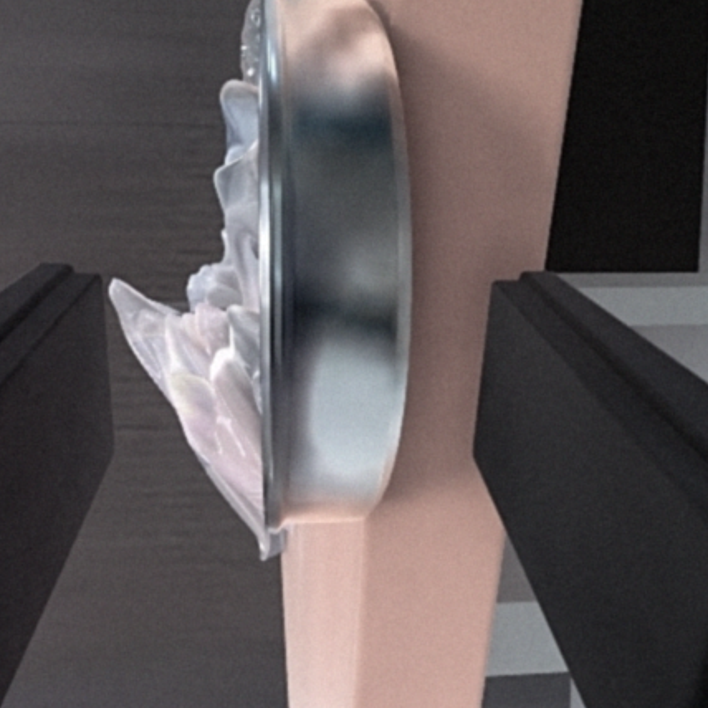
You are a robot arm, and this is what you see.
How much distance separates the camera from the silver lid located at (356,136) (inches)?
Approximately 2.7 inches.
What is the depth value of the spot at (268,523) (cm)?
Approximately 8.8 centimetres.
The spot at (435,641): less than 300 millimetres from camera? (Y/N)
Y.
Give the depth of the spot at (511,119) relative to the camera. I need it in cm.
Approximately 8.6 centimetres.
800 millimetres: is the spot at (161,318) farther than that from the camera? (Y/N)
N.
